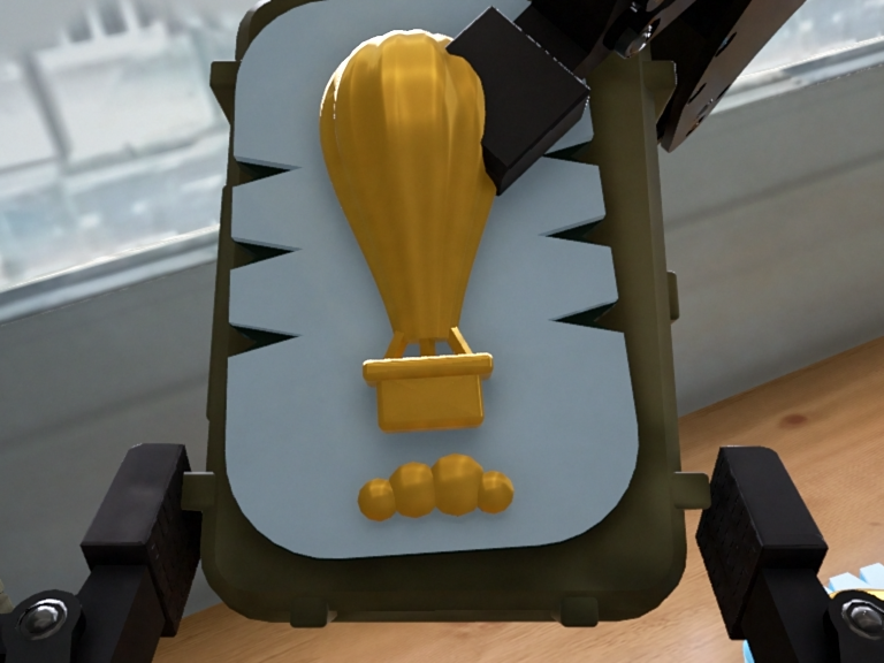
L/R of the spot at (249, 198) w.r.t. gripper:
left
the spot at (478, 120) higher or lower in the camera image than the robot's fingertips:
higher
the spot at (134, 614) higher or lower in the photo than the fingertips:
lower
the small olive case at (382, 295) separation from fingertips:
30mm
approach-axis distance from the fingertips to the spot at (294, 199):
23mm
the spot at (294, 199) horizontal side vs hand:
left
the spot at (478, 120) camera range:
101mm
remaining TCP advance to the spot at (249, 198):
23mm
